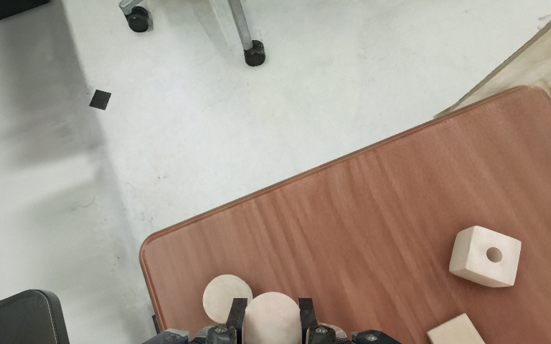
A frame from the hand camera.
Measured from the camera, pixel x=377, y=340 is 14.5 centimeters away.
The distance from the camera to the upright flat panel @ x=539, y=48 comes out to 32.4 centimeters.
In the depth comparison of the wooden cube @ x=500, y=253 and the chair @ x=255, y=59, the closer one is the wooden cube.
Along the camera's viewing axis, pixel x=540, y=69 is 33.2 centimeters out.
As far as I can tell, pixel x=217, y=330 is 15.4 centimeters from the camera.
